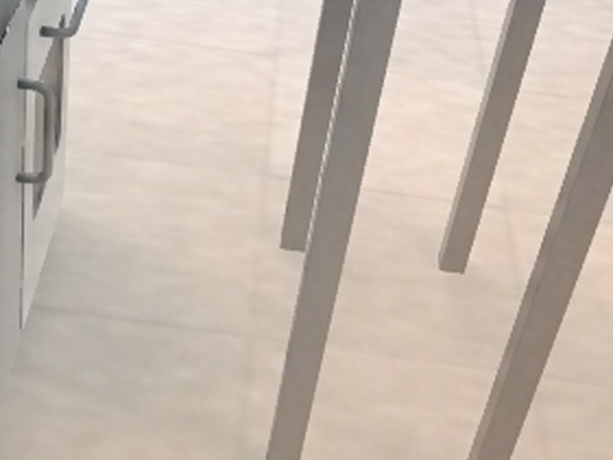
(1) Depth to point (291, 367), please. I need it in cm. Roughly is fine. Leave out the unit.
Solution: 111
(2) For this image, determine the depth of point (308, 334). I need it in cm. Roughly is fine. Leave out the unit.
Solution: 109
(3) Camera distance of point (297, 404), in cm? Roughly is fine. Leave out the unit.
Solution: 114
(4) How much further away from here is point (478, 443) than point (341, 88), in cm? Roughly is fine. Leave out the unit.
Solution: 23
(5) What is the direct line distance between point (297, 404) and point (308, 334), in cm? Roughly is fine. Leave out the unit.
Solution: 8
